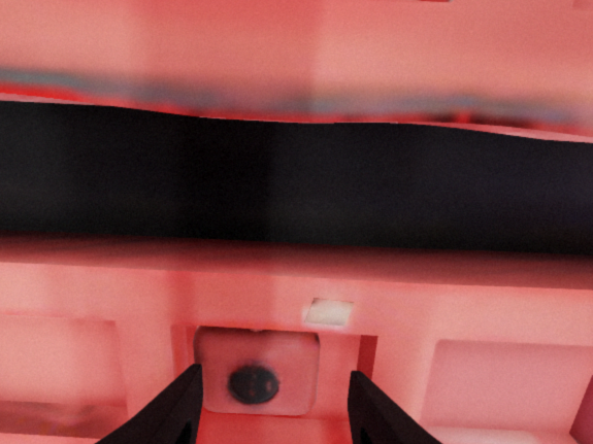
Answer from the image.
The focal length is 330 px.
Question: Are my fingertips within 0.031 metres of pixel 493,399? Format: JSON
Answer: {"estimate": false}

Question: Are my fingertips within 0.03 metres of pixel 76,414? Format: JSON
Answer: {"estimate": false}

Question: Are my fingertips within 0.032 metres of pixel 206,146? Format: JSON
Answer: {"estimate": false}

